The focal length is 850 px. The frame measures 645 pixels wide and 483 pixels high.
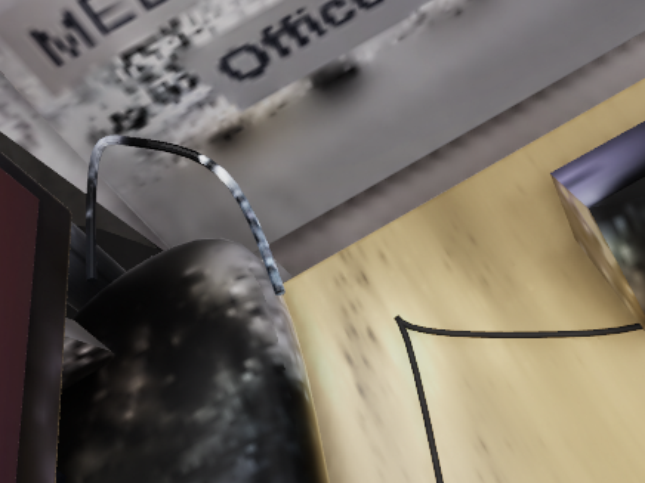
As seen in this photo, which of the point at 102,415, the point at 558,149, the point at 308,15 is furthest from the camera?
the point at 308,15

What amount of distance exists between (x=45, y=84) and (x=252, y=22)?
90 millimetres

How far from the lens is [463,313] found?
1.037 feet

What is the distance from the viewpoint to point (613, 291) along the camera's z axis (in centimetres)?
30.2

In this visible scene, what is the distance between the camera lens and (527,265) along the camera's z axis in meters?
0.32

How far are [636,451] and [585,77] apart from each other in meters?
0.33

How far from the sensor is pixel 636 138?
0.29 meters

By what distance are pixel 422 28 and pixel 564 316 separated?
18.4 cm

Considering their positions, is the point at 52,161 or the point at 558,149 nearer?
the point at 558,149

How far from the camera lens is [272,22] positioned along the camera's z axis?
1.271 feet

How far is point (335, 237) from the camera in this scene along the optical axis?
22.32 inches

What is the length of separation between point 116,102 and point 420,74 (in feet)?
0.52

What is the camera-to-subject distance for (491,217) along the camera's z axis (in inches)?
13.10

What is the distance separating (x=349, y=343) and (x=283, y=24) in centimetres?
15.3

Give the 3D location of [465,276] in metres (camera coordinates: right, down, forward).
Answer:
(0.055, 0.014, 0.323)

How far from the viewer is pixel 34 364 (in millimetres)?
198

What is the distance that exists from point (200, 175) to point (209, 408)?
7.05 inches

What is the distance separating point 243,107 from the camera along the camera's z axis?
417mm

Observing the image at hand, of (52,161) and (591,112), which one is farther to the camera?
(52,161)

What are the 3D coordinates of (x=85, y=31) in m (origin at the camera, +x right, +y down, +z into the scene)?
(-0.094, -0.083, 0.354)

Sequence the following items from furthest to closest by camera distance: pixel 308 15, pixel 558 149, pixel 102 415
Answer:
pixel 308 15, pixel 558 149, pixel 102 415

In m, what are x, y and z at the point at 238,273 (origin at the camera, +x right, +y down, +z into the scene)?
(-0.030, 0.012, 0.316)
